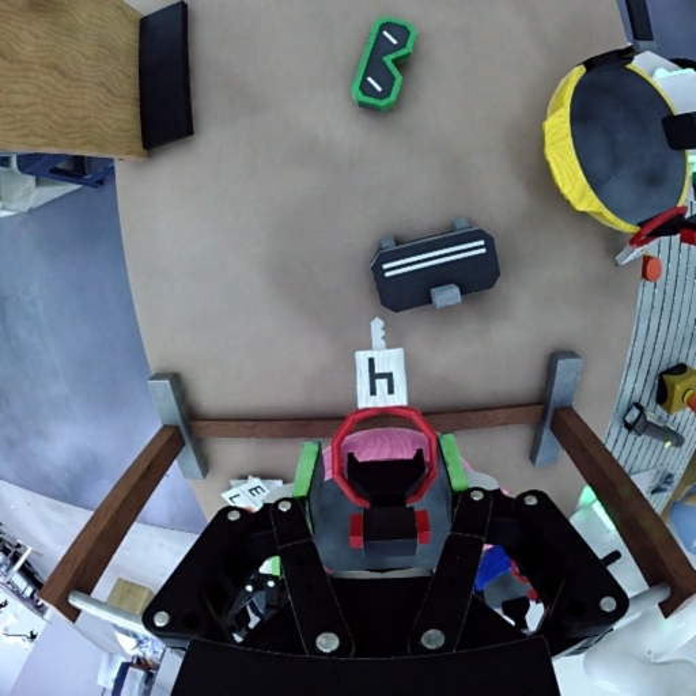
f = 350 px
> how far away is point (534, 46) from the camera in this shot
219mm
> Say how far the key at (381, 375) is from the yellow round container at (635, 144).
353mm
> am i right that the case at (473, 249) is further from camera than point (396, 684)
yes
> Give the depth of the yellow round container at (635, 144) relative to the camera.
225mm
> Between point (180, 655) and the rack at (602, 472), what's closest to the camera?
point (180, 655)
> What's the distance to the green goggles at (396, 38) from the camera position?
215mm
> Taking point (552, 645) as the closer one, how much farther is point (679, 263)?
338mm
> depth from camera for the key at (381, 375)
224mm
